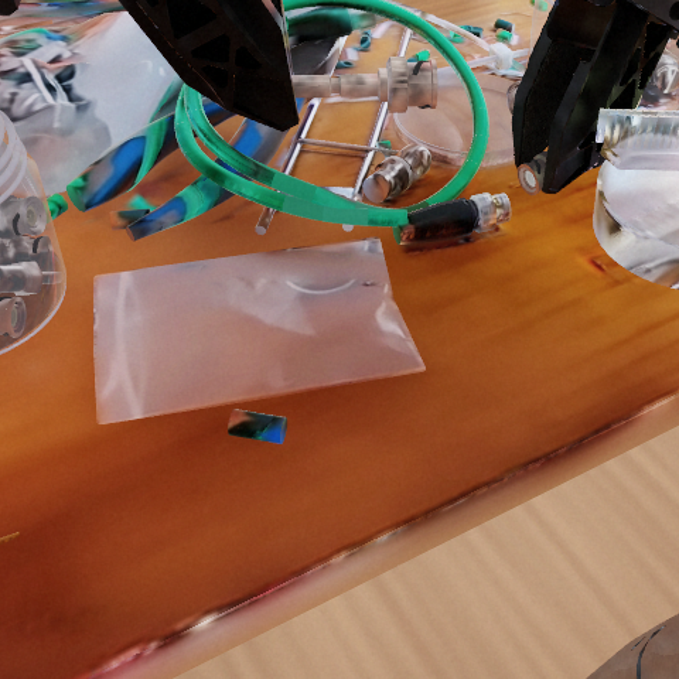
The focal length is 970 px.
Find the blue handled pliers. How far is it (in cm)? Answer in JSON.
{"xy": [116, 173], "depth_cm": 36.3}
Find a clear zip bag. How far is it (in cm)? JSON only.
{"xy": [294, 297], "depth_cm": 33.1}
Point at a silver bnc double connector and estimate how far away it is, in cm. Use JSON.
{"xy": [418, 82], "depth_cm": 25.9}
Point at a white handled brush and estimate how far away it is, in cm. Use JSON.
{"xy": [665, 152], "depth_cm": 34.5}
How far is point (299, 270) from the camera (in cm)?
34.2
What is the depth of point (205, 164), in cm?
35.6
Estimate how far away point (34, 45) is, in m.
0.415
